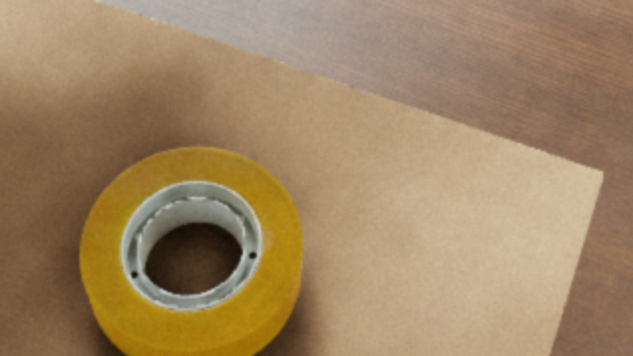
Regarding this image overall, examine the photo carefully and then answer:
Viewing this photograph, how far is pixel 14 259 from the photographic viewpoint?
0.330 metres

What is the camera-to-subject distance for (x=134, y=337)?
30.3 centimetres

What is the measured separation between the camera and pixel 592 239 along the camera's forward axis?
17.88 inches

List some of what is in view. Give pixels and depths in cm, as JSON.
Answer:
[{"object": "yellow tape roll", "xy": [172, 176], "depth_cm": 32.1}]

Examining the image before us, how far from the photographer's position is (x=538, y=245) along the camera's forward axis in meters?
0.338

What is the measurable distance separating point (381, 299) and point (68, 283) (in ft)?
0.264

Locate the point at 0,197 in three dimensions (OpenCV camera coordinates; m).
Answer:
(-0.084, 0.005, 0.338)

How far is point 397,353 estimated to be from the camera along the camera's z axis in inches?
12.74

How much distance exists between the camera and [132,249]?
0.319 meters

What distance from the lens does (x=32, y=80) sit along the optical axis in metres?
0.354

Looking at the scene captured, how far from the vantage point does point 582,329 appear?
43.9 cm

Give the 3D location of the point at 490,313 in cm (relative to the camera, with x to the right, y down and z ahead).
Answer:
(4.5, 3.5, 32.9)
